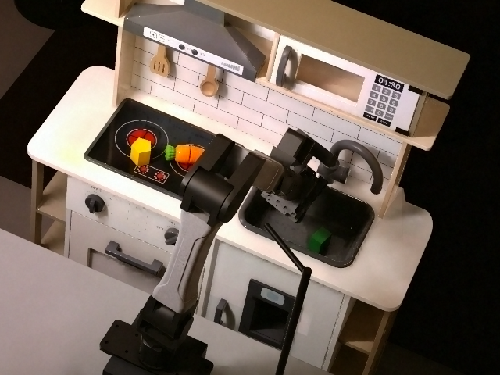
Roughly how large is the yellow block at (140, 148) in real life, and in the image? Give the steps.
True size ~ 5.6 cm
Opposite edges: (139, 166), (142, 138)
Apparent size = sqrt((142 - 139)**2 + (166 - 138)**2) = 28 px
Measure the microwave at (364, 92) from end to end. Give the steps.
True size ~ 27.1 cm
Opposite edges: (275, 58), (414, 112)
Apparent size = sqrt((414 - 275)**2 + (112 - 58)**2) = 149 px
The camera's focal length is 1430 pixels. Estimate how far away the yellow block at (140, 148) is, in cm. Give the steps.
Distance from the camera = focal length * true size / apparent size = 1430 * 5.6 / 28 = 286.0 cm
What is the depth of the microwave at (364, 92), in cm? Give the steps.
Distance from the camera = focal length * true size / apparent size = 1430 * 27.1 / 149 = 260.1 cm
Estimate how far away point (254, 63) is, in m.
2.654
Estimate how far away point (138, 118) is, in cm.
291.3
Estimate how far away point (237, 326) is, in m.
2.949
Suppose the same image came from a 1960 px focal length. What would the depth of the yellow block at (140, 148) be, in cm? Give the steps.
Distance from the camera = focal length * true size / apparent size = 1960 * 5.6 / 28 = 392.0 cm
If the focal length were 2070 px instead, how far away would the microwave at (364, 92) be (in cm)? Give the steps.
Distance from the camera = focal length * true size / apparent size = 2070 * 27.1 / 149 = 376.5 cm
